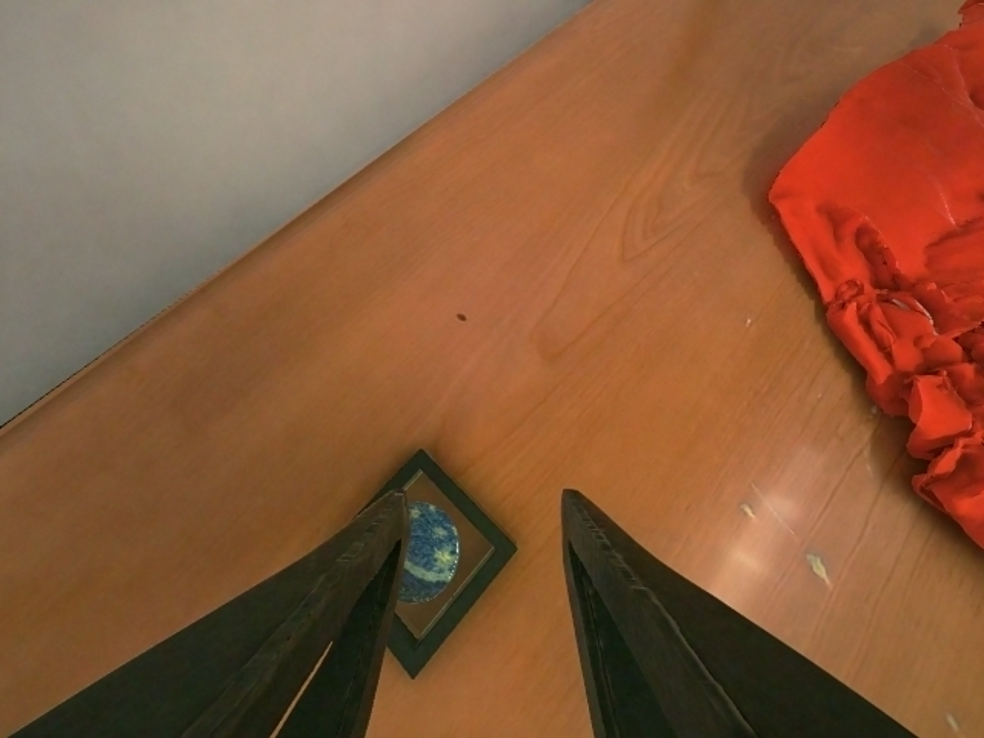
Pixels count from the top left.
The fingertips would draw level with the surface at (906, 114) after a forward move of 182mm.
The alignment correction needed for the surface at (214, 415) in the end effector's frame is 167mm left and 16mm down.
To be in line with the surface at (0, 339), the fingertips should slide 287mm left.
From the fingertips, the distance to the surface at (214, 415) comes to 189mm.
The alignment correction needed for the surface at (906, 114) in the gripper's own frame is 291mm right and 168mm up.
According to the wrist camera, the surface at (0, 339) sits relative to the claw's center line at 29mm up.
